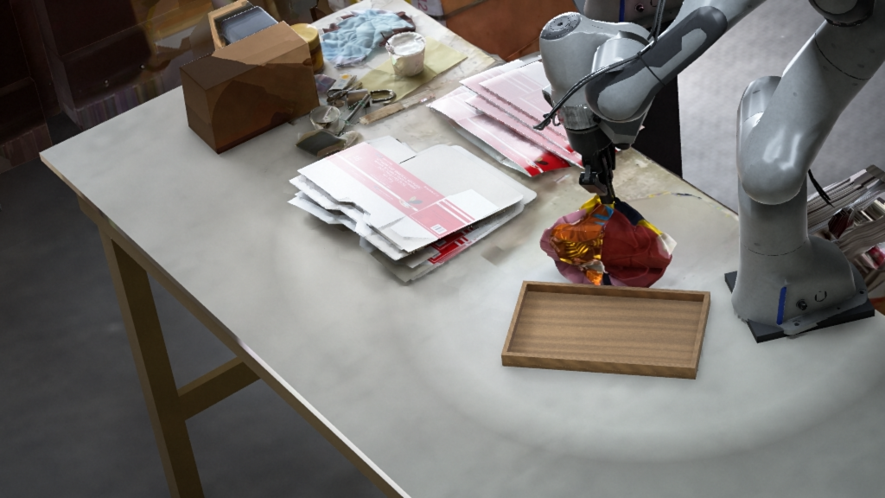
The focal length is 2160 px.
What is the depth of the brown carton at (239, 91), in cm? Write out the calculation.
Physical size ≈ 26.3 cm
Edges: (186, 116), (310, 60)
Size in the image = √((310 − 186)² + (116 − 60)²) = 136 px
Depth = focal length × physical size ÷ size in the image = 2160 × 26.3 ÷ 136 = 417.7 cm
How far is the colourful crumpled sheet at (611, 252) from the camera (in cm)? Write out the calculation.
Physical size ≈ 19.2 cm
Edges: (564, 216), (652, 284)
Size in the image = √((652 − 564)² + (284 − 216)²) = 111 px
Depth = focal length × physical size ÷ size in the image = 2160 × 19.2 ÷ 111 = 373.6 cm
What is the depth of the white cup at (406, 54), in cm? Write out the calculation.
Physical size ≈ 6.9 cm
Edges: (388, 54), (424, 54)
Size in the image = 424 − 388 = 36 px
Depth = focal length × physical size ÷ size in the image = 2160 × 6.9 ÷ 36 = 414.0 cm
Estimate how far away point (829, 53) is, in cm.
323.7
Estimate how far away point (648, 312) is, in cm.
362.0
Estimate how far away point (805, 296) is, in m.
3.535
